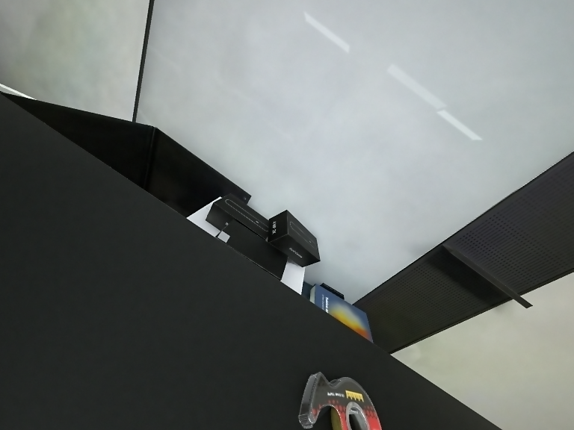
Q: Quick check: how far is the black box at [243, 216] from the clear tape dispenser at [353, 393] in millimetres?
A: approx. 465 mm
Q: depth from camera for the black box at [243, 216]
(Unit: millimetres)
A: approx. 564 mm
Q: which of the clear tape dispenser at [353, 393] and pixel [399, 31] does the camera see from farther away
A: pixel [399, 31]
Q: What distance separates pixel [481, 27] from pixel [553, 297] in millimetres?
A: approx. 819 mm
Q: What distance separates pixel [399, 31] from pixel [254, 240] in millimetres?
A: approx. 640 mm
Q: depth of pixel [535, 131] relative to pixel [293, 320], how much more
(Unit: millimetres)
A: approx. 199 mm
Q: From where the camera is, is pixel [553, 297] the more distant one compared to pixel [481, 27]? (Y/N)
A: Y
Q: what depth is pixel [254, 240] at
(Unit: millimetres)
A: approx. 513 mm
